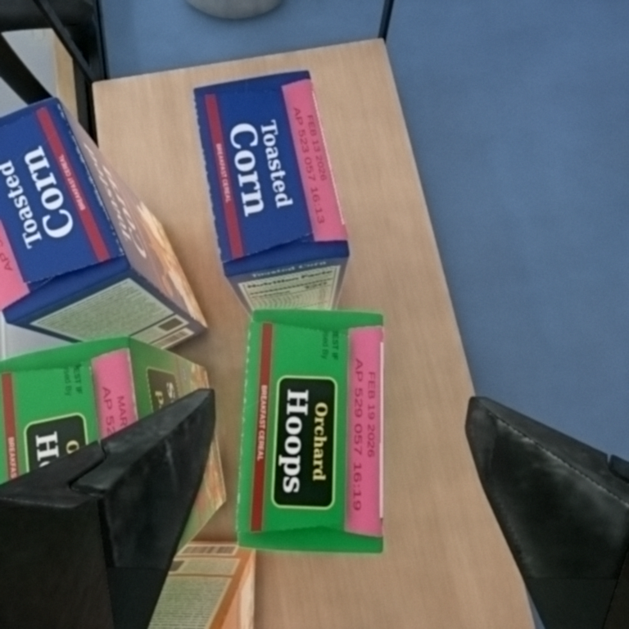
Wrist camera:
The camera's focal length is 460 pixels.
Work out how far the blue cereal box @ (x=279, y=268) is from the camera's viewpoint. -> Around 155 mm
Work out how far the green cereal box @ (x=323, y=465) is from the camera's viewpoint. -> Around 138 mm
Work out how far the point at (x=228, y=569) is from the camera's viewpoint. -> Around 200 mm
Work out how far the point at (x=280, y=74) is from the camera's viewpoint. -> Around 168 mm
Work out how far the point at (x=291, y=233) is from the camera's viewpoint. -> Around 154 mm
